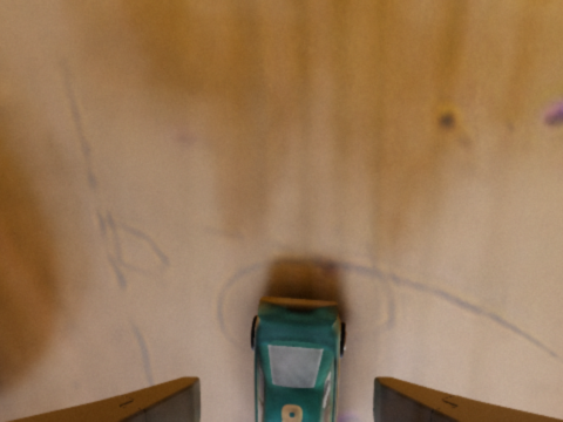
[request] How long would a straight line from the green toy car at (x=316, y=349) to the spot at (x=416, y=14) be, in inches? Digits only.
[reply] 3.5
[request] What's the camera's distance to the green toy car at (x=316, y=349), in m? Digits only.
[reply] 0.223
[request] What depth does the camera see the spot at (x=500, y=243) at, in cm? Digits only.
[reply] 21.5
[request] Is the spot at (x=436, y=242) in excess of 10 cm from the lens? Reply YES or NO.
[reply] YES
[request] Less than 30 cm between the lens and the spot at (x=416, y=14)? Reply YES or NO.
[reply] YES
